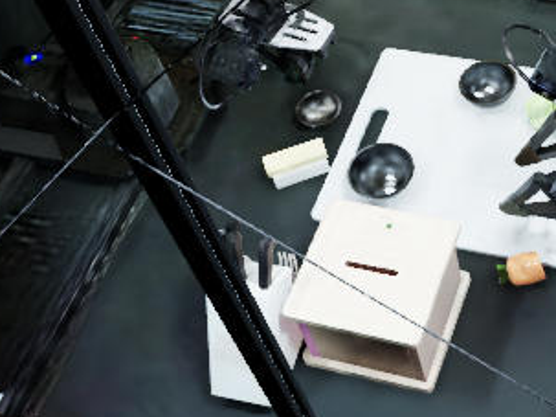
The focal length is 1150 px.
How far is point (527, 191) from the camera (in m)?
1.133
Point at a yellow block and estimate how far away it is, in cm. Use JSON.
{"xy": [298, 160], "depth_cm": 139.3}
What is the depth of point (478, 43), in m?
1.494
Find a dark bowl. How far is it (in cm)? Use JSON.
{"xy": [367, 180], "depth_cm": 138.2}
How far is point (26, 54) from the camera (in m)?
1.524
